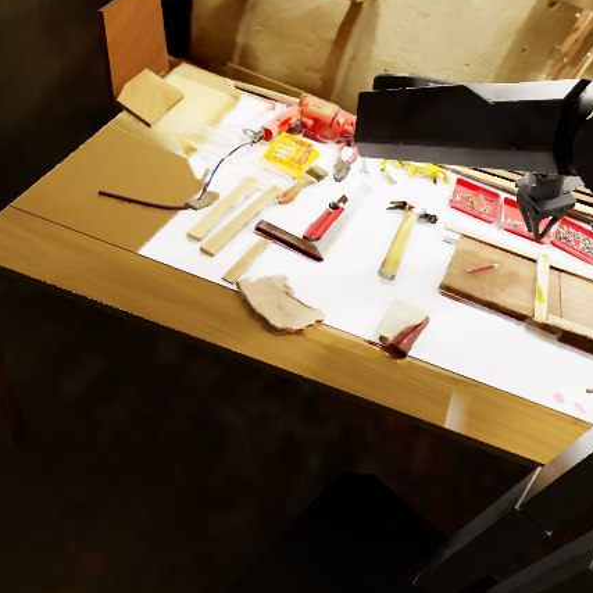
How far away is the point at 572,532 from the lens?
154.2 cm

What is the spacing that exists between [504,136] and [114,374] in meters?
1.355

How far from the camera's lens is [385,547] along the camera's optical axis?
1.127 meters

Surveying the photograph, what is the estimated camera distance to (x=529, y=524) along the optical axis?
54.9 cm

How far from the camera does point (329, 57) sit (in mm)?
1340

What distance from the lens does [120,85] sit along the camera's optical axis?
1217 millimetres

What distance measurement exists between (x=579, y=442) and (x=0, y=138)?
73.14 inches

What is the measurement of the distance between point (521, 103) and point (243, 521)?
119.2cm

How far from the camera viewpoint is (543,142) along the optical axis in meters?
0.523

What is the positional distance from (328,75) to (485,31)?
0.366m

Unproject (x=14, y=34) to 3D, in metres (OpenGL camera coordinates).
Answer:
(-0.753, 0.686, -1.531)

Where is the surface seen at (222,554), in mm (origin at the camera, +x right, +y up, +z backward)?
(-188, -670, -1273)

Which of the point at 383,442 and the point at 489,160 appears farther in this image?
the point at 383,442

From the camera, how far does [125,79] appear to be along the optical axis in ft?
4.053

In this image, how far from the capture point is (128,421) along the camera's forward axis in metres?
1.491
